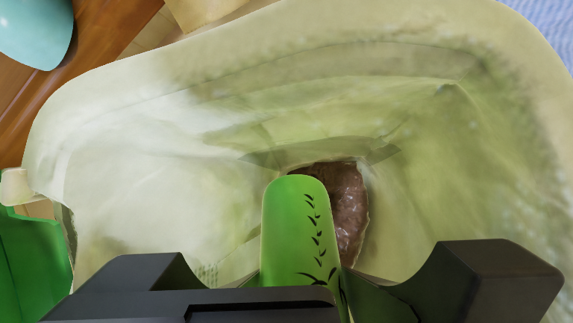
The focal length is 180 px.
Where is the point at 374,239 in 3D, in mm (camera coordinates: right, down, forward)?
(109, 97, 223)

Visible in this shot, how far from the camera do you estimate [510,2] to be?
7.29 inches

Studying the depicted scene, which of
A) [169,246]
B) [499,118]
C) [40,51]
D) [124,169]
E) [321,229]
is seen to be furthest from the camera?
[40,51]

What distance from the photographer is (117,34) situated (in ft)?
0.62

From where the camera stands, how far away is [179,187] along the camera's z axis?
0.354ft

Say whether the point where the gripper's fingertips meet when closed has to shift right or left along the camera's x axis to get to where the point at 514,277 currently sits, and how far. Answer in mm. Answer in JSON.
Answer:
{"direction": "right", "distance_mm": 39}

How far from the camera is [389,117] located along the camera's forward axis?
107mm

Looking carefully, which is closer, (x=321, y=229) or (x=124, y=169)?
(x=124, y=169)

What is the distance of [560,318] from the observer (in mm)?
54

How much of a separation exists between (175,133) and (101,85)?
0.03 m

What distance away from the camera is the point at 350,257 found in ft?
0.73

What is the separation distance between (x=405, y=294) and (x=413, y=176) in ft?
0.31

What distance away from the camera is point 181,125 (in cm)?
7.5

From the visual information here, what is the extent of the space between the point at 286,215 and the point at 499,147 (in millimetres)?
112

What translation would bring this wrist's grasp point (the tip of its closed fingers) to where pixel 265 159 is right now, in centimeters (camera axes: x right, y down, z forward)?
(-3.2, -9.0, 4.0)

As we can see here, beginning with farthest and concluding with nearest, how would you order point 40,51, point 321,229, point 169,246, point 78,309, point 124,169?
point 40,51 > point 321,229 > point 169,246 > point 124,169 > point 78,309

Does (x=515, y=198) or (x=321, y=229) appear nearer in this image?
(x=515, y=198)

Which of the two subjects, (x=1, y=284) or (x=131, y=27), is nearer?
(x=1, y=284)

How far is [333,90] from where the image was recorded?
0.07 m

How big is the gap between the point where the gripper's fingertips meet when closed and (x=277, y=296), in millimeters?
125

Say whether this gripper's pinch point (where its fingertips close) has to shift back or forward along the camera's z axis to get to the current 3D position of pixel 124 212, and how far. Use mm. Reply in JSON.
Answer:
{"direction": "back", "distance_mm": 56}

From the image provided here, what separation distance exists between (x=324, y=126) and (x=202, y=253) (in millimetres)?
119

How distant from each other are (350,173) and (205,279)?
0.18 m

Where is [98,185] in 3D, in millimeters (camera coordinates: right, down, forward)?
(-82, 10, 79)

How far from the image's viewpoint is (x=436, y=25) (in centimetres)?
4.7

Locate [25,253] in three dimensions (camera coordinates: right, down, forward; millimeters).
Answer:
(-109, 38, 75)

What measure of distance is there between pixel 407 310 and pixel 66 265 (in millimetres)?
138
